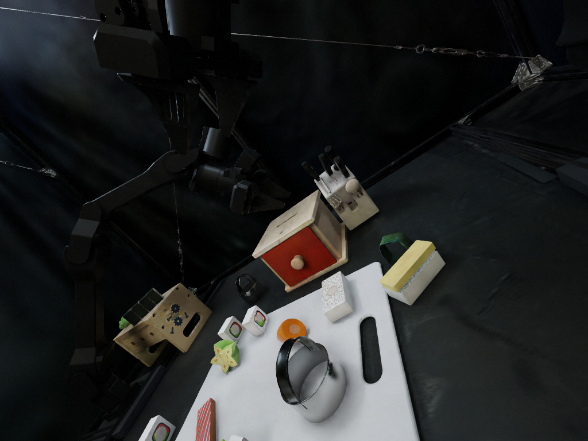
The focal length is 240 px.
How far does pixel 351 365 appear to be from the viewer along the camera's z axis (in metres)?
0.266

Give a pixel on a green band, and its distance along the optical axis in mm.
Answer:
(402, 238), 329 mm

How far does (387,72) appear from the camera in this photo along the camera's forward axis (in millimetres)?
565

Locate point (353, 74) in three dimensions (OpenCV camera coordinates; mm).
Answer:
(141, -344, 578)

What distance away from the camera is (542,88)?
0.473 metres

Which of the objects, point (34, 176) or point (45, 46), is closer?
point (45, 46)

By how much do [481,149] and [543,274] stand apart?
31.6 cm

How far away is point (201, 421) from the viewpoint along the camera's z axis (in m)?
0.336

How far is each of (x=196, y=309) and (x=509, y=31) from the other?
0.961m

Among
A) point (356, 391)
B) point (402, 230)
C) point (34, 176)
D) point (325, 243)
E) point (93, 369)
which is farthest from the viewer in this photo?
point (34, 176)

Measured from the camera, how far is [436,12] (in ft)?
1.659

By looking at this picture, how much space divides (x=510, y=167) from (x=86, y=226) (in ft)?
2.414

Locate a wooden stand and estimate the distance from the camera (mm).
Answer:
(174, 318), 622 mm

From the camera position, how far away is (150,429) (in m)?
0.367

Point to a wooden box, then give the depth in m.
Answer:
(310, 232), 0.429 m

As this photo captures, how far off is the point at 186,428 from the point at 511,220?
1.719ft

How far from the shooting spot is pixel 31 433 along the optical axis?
0.548 m

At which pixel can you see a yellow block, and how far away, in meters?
(390, 282), 0.284 meters

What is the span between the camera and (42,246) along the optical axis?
2.309 ft

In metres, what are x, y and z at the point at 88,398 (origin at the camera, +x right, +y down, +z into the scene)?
(-0.425, 0.367, 0.504)

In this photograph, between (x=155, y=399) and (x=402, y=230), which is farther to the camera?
(x=155, y=399)
